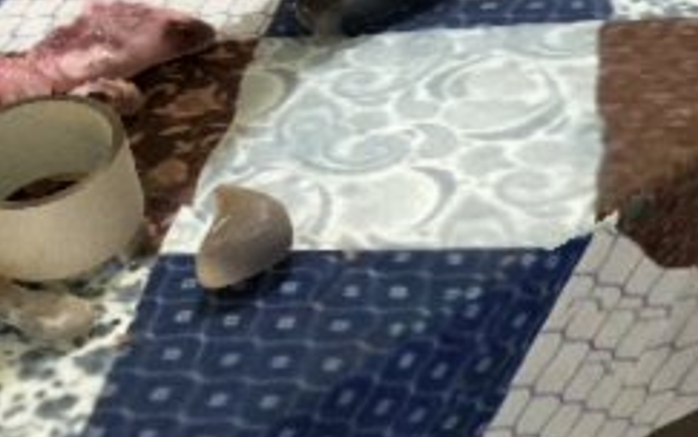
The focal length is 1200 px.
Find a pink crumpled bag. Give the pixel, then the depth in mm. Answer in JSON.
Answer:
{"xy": [84, 47], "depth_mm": 714}

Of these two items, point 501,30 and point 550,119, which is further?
point 501,30

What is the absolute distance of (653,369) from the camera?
0.649m

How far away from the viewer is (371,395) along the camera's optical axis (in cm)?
52.6

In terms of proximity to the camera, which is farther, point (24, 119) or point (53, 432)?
point (24, 119)

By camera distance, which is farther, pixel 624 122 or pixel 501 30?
pixel 501 30

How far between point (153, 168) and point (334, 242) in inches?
5.06

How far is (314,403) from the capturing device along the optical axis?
50.9 cm

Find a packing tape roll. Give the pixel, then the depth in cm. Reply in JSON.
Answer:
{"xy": [35, 133], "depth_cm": 61.8}

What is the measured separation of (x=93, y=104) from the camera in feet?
1.969

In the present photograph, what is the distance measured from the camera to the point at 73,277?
593mm

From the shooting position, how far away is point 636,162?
0.595 metres

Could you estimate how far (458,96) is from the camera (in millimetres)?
663

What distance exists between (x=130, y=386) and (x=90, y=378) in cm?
2.1

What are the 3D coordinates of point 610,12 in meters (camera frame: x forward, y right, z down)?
(0.705, 0.153, -0.120)

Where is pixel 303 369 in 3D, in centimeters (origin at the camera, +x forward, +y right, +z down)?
(52.0, -2.0, 6.5)

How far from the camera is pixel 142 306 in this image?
569mm

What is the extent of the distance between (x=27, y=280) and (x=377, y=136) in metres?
0.197

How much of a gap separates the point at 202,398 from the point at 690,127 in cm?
28.2
